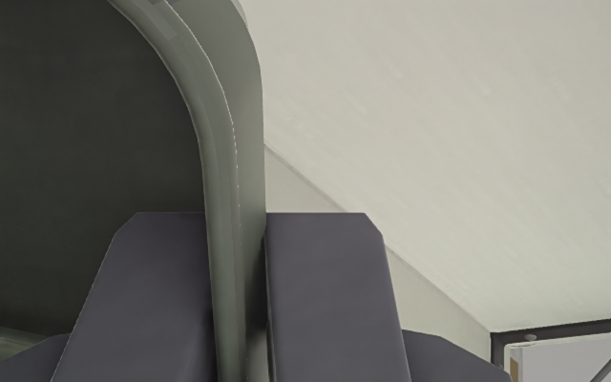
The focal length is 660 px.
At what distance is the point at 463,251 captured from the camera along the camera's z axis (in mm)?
414

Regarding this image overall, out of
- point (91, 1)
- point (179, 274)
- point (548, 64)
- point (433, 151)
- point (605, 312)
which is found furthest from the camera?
point (605, 312)

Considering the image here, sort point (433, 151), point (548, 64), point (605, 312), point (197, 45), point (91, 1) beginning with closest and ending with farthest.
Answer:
1. point (197, 45)
2. point (91, 1)
3. point (548, 64)
4. point (433, 151)
5. point (605, 312)

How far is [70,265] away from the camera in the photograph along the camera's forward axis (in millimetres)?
144

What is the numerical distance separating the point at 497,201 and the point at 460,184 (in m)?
0.025

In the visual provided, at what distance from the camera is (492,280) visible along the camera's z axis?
439 millimetres

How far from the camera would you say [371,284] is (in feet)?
0.270

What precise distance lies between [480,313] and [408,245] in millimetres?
106

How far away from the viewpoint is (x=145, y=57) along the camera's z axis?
11.7 cm

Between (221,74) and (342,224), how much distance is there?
31 millimetres

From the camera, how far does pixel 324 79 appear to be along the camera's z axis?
30.5cm

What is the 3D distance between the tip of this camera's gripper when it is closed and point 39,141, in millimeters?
58

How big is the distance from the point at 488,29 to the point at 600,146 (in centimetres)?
9.2

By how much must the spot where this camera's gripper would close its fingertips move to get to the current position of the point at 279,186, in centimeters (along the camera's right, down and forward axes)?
(-0.6, -1.5, 25.4)

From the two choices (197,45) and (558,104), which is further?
(558,104)

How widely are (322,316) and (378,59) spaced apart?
0.741 feet

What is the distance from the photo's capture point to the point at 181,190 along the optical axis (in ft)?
0.416

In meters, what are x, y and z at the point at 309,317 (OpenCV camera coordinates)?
(0.001, 0.015, 0.077)

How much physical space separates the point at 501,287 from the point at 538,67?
20.8 centimetres

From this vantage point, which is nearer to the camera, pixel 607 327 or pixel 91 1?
pixel 91 1

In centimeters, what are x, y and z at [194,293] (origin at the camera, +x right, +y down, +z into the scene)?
(-1.4, 1.3, 8.1)

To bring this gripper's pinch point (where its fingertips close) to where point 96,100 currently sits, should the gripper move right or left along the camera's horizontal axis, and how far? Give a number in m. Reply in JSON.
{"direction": "left", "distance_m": 0.031}

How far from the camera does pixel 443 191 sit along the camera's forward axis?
36.4 centimetres

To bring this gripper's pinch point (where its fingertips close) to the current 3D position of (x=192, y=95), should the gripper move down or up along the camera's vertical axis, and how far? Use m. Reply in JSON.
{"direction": "up", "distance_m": 0.022}

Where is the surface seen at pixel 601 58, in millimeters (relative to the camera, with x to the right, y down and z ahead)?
(120, -54, 268)

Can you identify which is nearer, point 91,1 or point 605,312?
point 91,1

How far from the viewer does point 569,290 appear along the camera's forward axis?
433 millimetres
